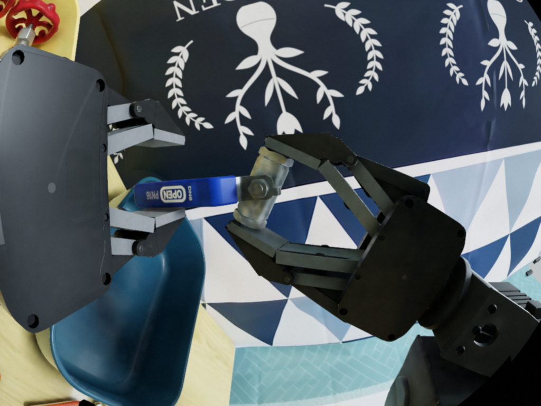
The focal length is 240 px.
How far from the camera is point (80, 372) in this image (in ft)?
0.446

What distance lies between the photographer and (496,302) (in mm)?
73

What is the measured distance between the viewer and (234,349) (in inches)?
18.66

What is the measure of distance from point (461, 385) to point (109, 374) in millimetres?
307

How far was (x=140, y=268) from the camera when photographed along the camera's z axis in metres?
0.278

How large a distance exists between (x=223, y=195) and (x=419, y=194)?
0.376 ft

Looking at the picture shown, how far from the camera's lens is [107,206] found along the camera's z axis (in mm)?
72

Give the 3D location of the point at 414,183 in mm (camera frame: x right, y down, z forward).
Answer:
(82, -11, 121)

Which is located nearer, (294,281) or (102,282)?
(102,282)

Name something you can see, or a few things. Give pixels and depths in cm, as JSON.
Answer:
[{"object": "small silver ball valve", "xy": [275, 168], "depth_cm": 14.9}]

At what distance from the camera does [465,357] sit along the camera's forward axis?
0.078 metres

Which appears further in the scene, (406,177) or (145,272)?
(145,272)

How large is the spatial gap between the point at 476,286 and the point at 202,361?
412mm

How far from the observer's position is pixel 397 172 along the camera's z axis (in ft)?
0.407

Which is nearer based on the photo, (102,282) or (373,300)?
(102,282)

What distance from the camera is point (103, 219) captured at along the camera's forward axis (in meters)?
0.071

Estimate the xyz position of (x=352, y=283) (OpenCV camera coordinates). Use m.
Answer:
(0.044, 0.043, 0.119)

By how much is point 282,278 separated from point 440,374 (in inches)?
5.21
